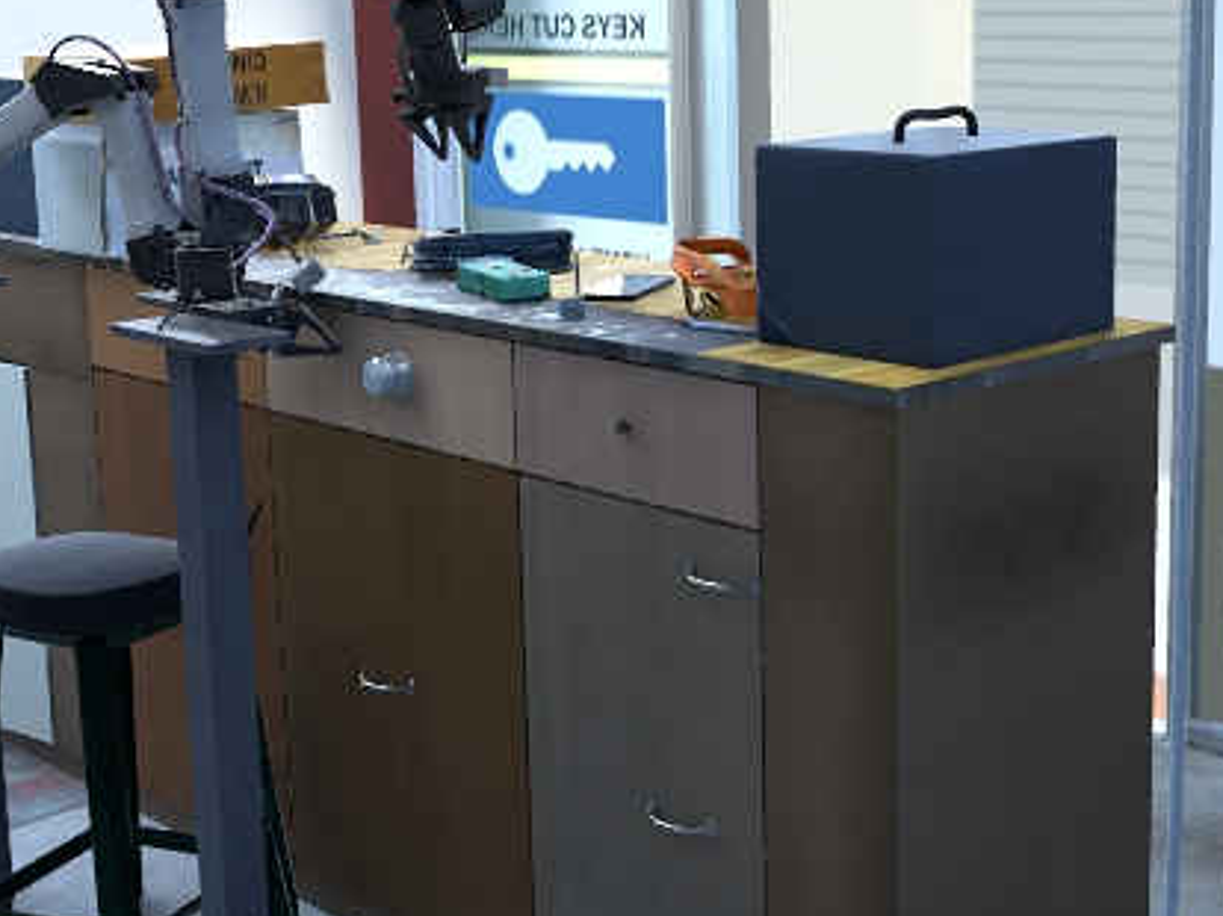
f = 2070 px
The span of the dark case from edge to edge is 39 centimeters.
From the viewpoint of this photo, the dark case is 216 centimeters away.
